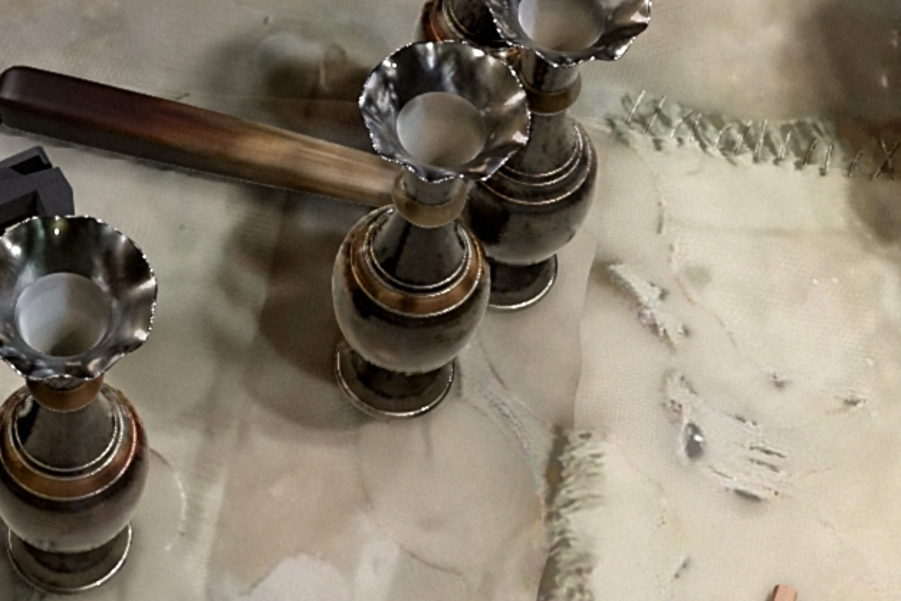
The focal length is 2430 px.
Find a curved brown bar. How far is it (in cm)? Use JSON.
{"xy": [61, 112], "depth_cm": 166.2}
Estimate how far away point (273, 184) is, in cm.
166.7
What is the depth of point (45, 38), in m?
1.75
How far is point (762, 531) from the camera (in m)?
1.54
